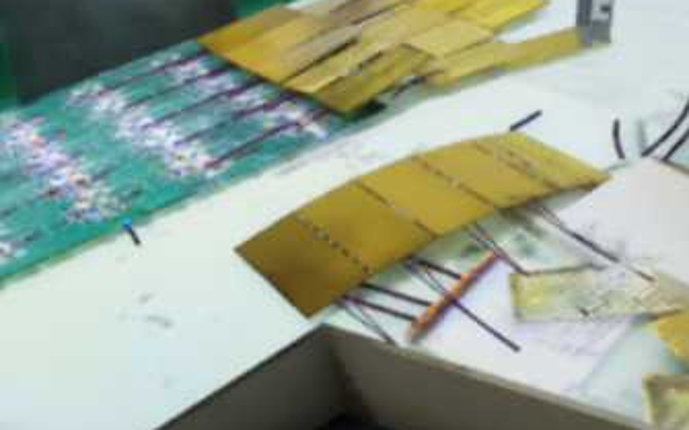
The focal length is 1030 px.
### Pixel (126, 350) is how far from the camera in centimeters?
31.4 cm.

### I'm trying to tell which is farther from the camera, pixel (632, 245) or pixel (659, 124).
Pixel (659, 124).

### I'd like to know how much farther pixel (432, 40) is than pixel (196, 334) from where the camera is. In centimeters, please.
16.1 cm.

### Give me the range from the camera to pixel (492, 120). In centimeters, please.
41.7 cm.

